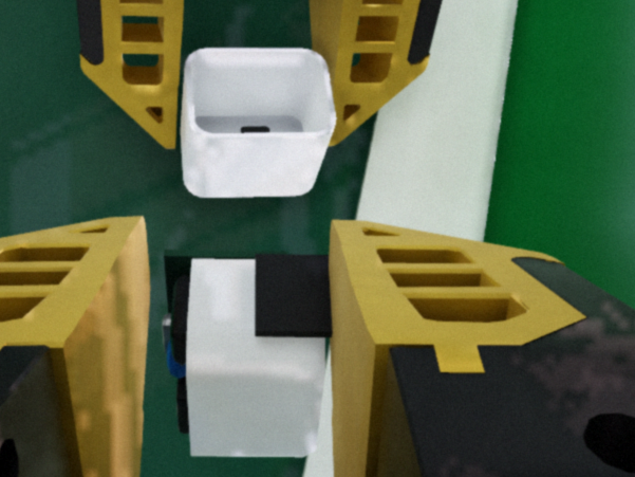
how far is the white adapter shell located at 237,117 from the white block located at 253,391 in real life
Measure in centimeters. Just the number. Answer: 14.2
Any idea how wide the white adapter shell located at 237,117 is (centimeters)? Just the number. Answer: 4.1
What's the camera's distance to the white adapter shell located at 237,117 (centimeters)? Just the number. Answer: 26.8
